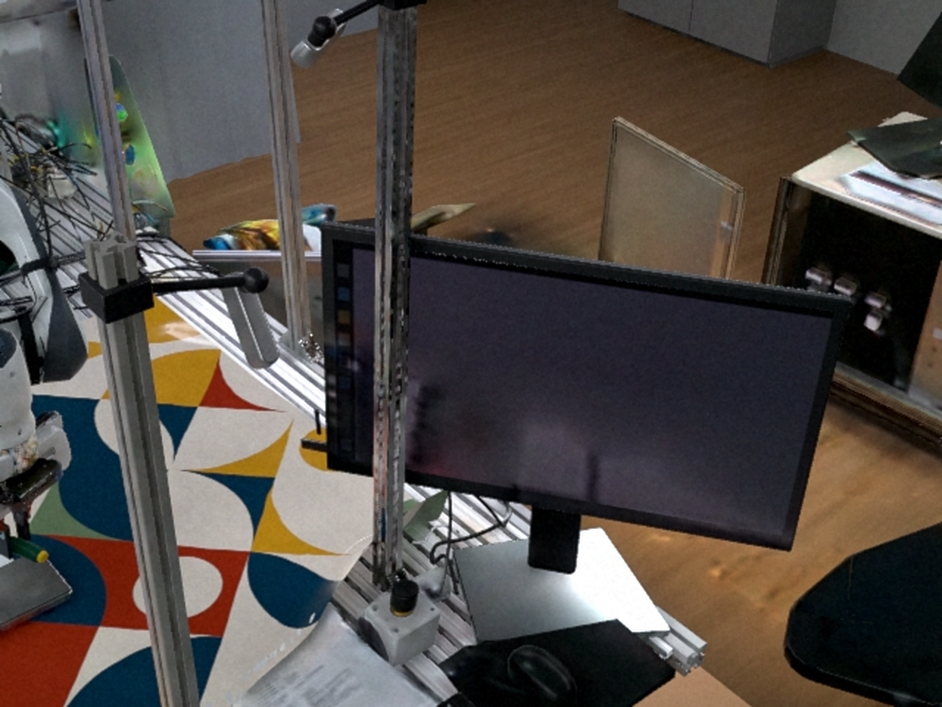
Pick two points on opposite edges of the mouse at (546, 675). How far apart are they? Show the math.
Physical size ≈ 6.1 cm
Opposite edges: (525, 697), (560, 663)
Size in pixels = √((560 − 525)² + (697 − 663)²) = 49 px
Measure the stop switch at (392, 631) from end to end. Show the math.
Physical size ≈ 9.6 cm
Opposite edges: (372, 649), (430, 600)
Size in pixels = √((430 − 372)² + (649 − 600)²) = 76 px
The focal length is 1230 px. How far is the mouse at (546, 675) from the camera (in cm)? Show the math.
Depth = focal length × physical size ÷ size in pixels = 1230 × 6.1 ÷ 49 = 153.1 cm
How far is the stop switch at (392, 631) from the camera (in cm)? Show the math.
Depth = focal length × physical size ÷ size in pixels = 1230 × 9.6 ÷ 76 = 155.4 cm
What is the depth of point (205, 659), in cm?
160.1
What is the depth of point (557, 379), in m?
1.511
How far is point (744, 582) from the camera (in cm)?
279.5
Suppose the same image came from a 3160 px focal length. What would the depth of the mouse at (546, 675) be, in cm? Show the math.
Depth = focal length × physical size ÷ size in pixels = 3160 × 6.1 ÷ 49 = 393.4 cm
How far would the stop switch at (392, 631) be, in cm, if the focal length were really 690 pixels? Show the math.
Depth = focal length × physical size ÷ size in pixels = 690 × 9.6 ÷ 76 = 87.2 cm
